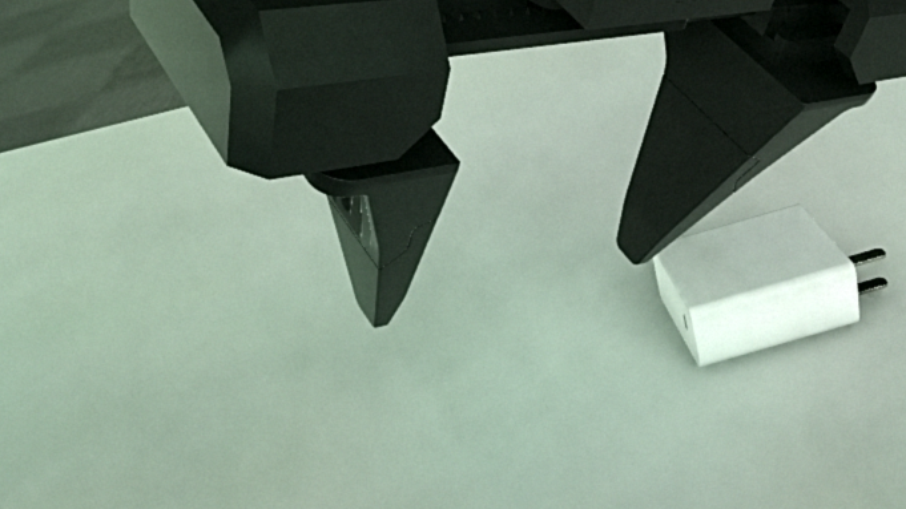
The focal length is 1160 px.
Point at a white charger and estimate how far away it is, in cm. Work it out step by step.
Pixel: (753, 257)
Edges: (667, 308), (876, 248)
Size in pixels = √((876 - 667)² + (308 - 248)²) = 217 px
True size ≈ 8.0 cm
Distance = focal length · true size / size in pixels = 1160 · 8.0 / 217 = 42.8 cm
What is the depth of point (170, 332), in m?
0.560
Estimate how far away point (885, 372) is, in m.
0.403
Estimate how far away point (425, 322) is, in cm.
50.9
